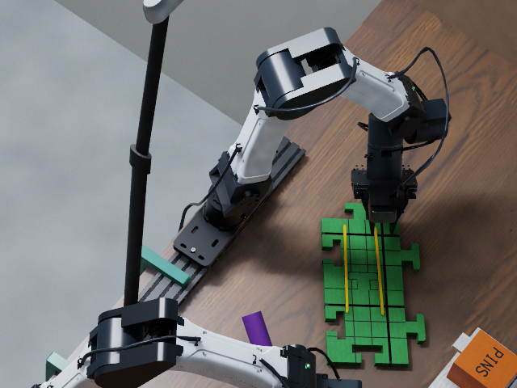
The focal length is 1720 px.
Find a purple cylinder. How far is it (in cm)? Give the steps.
Pixel: (253, 322)
Edge pixels: (247, 335), (266, 328)
Size in the image = √((266 - 247)² + (335 - 328)²) = 20 px
Physical size ≈ 3.1 cm
Distance from the camera = focal length · physical size / size in the image = 1720 · 3.1 / 20 = 266.6 cm
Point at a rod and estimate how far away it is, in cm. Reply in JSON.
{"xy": [375, 229], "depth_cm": 285.1}
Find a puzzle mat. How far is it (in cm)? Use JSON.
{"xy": [330, 230], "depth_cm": 284.6}
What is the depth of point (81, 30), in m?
3.908
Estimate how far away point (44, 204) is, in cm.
367.2
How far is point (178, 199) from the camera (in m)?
3.715
